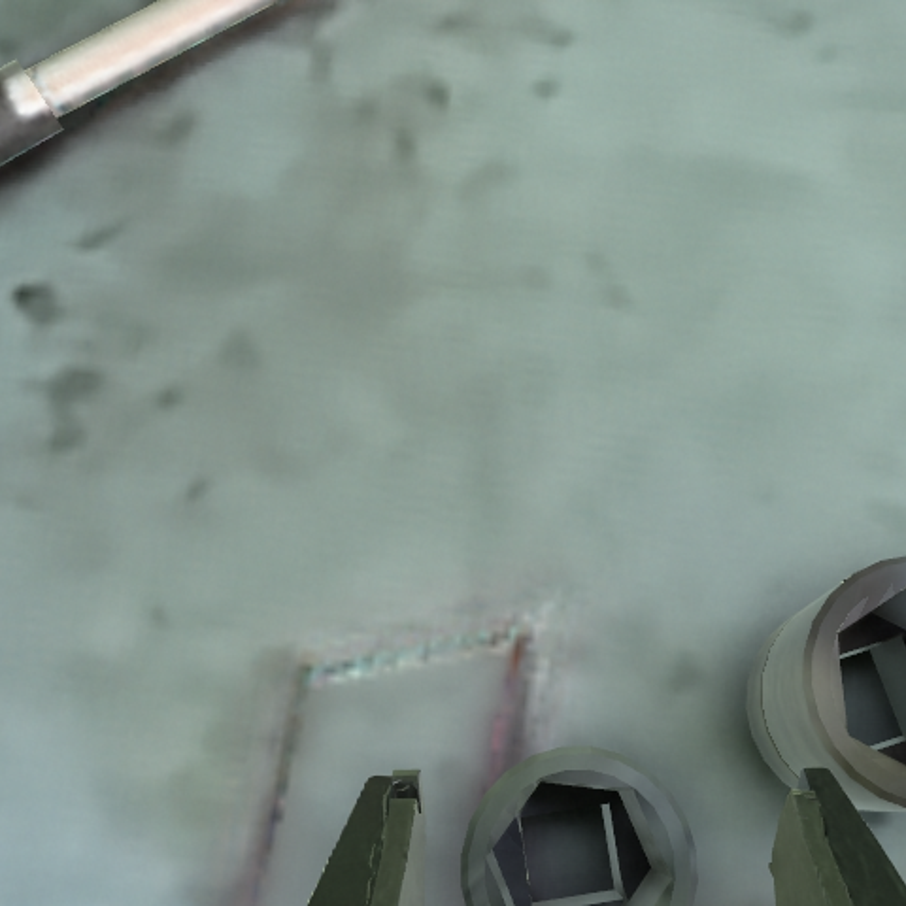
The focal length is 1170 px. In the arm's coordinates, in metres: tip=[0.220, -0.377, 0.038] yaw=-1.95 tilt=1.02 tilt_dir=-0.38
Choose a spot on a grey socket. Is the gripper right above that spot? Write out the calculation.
Grey socket: at (620, 786)
Going straight down, the gripper lands at: (581, 810)
Offset right in the picture ≈ 0.002 m
Offset up in the picture ≈ 0.002 m
Picture right, in the arm's axes = (cos(yaw), sin(yaw)) = (cos(-1.95), sin(-1.95)) = (-0.370, -0.929)
Picture up, in the arm's axes = (-sin(yaw), cos(yaw)) = (0.929, -0.370)
Move = offset right × picture right + offset up × picture up = 0.002 × (-0.370, -0.929) + 0.002 × (0.929, -0.370) = (0.001, -0.003) m
Target = tip + move = (0.220, -0.377) + (0.001, -0.003) = (0.221, -0.380) m
Length of the move = √(0.001² + (-0.003)²) = 0.003 m
Lined up (within 0.02 m)? 0.003 < 0.02, so yes
